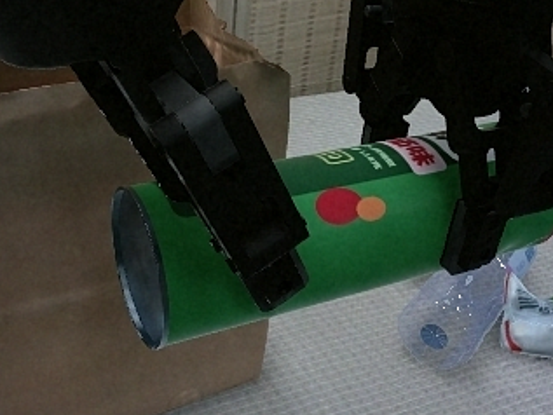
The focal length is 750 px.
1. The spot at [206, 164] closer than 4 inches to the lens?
no
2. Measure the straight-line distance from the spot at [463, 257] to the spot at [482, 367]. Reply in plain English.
Looks like 13.8 inches.
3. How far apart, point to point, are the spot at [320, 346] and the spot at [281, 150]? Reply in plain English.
About 9.0 inches.
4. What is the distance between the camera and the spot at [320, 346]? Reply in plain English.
The depth is 25.5 inches.
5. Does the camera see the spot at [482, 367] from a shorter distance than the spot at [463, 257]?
no
